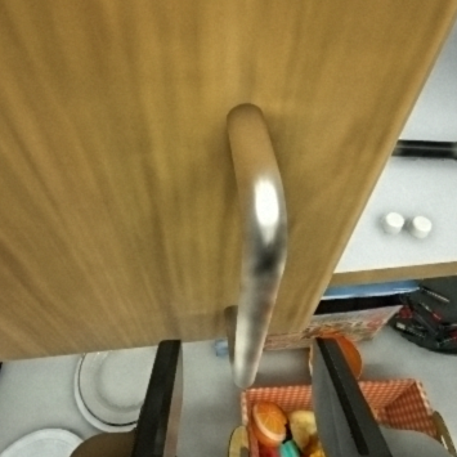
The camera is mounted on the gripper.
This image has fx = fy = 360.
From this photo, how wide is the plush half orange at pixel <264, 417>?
The physical width of the plush half orange at pixel <264, 417> comes out to 0.055 m.
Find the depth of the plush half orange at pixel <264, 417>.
From the viewpoint of this photo, the plush half orange at pixel <264, 417> is 0.508 m away.
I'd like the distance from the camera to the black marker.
The black marker appears at a camera distance of 0.231 m.
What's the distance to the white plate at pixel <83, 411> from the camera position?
The scene depth at the white plate at pixel <83, 411> is 0.573 m.
